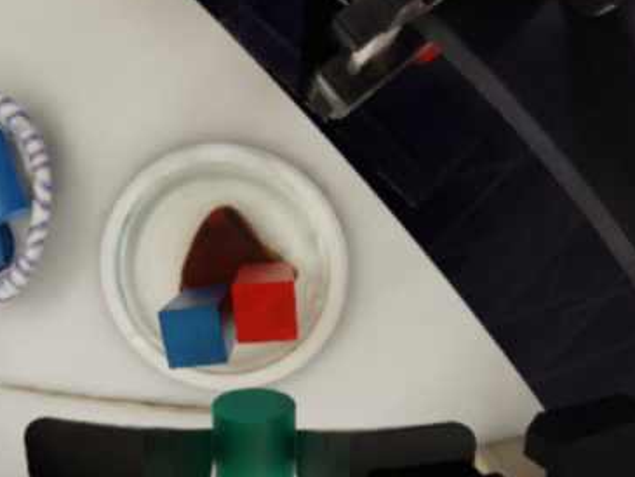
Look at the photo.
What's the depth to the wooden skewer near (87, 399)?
Looks like 285 millimetres.
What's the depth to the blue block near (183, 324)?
Looks like 210 millimetres.
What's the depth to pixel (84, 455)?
Looks like 83 millimetres.
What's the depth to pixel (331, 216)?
Looks like 265 millimetres.
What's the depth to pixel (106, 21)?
Looks like 262 millimetres.
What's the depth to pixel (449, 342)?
Looks like 296 millimetres.
